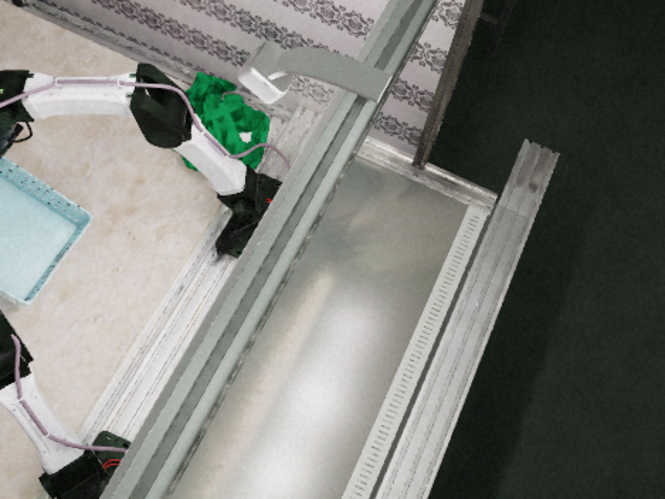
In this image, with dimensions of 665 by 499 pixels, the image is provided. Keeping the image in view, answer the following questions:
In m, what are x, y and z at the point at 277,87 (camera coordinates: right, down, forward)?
(-0.049, -0.147, 0.743)

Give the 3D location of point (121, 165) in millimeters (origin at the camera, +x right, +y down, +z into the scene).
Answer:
(-448, -181, 1793)

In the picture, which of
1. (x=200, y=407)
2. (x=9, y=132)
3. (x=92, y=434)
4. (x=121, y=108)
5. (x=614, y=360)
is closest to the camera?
(x=200, y=407)

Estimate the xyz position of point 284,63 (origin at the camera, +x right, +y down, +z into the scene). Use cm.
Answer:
(-4.2, -16.6, 72.9)

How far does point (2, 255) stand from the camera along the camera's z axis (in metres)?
1.611

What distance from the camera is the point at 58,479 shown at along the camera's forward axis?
4.452 feet

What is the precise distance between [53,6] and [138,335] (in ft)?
2.906

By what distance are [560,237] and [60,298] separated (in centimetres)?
167.1

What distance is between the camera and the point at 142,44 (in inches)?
78.10

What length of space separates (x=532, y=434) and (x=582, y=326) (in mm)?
398

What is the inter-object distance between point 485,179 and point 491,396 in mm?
758

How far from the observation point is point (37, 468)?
1518 mm

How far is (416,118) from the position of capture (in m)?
1.750

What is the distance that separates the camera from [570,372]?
2502mm

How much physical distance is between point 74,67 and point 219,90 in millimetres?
335

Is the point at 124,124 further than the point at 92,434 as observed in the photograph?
Yes

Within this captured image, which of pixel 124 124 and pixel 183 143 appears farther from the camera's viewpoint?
pixel 124 124

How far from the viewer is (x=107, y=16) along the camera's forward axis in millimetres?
1949

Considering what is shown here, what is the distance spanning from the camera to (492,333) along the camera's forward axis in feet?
8.319

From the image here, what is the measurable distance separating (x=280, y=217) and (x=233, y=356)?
117 millimetres

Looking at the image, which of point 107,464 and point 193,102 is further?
point 193,102

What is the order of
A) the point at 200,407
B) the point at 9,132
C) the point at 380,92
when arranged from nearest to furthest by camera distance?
1. the point at 200,407
2. the point at 380,92
3. the point at 9,132

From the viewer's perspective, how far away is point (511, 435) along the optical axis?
2.403 m
